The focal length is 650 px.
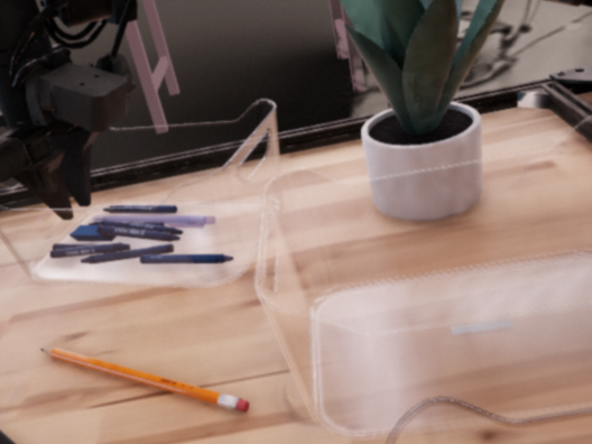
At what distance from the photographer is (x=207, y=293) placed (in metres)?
0.52

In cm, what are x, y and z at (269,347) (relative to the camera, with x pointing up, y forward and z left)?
(-8.7, 45.0, 1.8)

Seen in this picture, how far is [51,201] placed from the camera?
1.827ft

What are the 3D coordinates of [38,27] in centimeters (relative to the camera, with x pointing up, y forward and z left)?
(14.7, 48.0, 19.4)

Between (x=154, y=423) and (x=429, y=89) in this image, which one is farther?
(x=429, y=89)

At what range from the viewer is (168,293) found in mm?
533

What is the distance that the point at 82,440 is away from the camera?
406 mm

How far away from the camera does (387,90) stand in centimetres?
52.1

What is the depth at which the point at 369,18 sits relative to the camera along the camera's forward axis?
55.4 centimetres

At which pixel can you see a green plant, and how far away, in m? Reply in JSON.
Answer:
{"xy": [432, 126], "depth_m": 0.543}

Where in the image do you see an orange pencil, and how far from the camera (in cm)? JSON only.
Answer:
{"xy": [63, 357], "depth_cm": 47.3}

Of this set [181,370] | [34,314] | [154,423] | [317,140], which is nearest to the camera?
[154,423]

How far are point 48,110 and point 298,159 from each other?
0.956 feet

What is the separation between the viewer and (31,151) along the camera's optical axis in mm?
503

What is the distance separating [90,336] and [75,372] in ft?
0.13

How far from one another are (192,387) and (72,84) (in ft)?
0.82

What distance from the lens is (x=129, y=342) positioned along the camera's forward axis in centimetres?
48.4

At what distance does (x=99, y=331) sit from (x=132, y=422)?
114 millimetres
